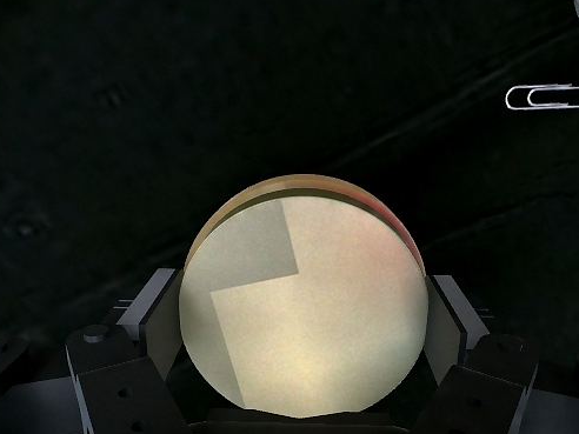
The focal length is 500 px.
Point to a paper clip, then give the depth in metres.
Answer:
(564, 104), 0.160 metres

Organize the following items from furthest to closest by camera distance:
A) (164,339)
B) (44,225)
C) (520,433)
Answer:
(44,225) > (164,339) > (520,433)

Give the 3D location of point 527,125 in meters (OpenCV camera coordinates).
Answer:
(0.078, -0.030, 0.164)

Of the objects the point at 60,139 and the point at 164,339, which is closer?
the point at 164,339

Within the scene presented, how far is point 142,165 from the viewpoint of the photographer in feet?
0.567

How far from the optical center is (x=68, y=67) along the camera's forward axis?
0.165 metres

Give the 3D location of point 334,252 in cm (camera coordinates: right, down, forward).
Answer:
(1.2, 1.0, 13.7)

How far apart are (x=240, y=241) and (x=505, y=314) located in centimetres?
10.8

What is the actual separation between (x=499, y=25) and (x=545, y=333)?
11.1 cm

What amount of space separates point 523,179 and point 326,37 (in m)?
0.081

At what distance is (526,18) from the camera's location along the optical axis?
155 mm

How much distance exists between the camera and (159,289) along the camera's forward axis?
0.132m

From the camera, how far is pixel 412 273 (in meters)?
0.138

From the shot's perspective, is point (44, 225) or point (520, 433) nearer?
point (520, 433)

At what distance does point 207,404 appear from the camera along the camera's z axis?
0.199 metres

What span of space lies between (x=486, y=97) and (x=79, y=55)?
131 millimetres

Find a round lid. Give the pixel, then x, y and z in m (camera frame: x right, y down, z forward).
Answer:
[332, 287], at (0.012, 0.020, 0.140)

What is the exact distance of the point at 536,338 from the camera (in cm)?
18.6

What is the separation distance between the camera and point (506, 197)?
0.561 ft
